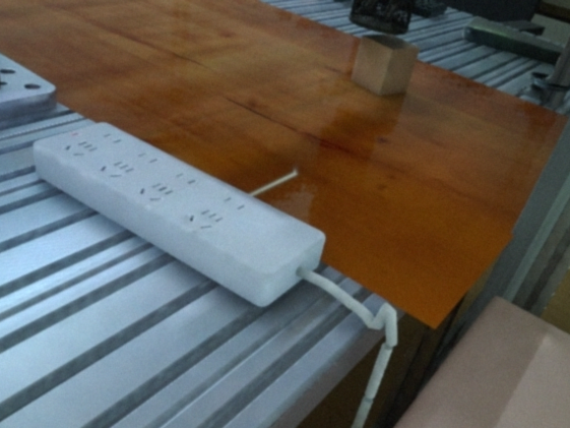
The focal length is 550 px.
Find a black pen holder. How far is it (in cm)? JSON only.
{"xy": [397, 28], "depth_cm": 71.2}
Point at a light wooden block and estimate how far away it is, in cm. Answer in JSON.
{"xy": [388, 59], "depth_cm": 73.0}
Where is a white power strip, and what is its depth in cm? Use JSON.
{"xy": [180, 214], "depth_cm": 39.3}
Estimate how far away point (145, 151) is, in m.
0.457
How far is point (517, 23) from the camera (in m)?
1.677
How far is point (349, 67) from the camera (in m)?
0.839
